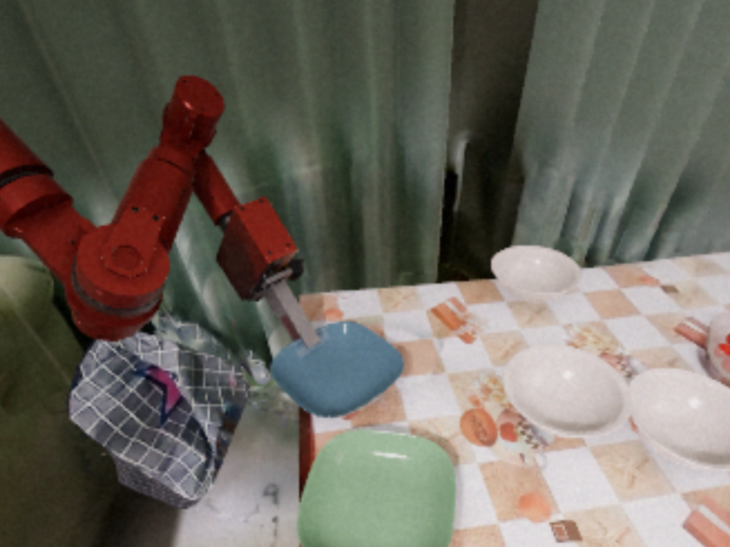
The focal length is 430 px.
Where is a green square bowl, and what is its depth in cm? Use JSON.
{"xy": [371, 476], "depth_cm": 45.5}
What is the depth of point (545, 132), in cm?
94.7
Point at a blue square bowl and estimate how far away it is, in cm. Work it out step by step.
Position in the image: (342, 389)
Opposite edges: (290, 399), (381, 338)
Apparent size = √((381 - 290)² + (399 - 338)²) = 110 px
Actual size ≈ 14.5 cm
Distance = focal length × actual size / apparent size = 430 × 14.5 / 110 = 56.7 cm
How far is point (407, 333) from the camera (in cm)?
62.7
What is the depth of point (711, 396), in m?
0.494
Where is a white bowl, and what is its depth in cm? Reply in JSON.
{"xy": [688, 414], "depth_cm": 50.4}
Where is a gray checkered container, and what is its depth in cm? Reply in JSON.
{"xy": [193, 425], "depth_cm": 102.6}
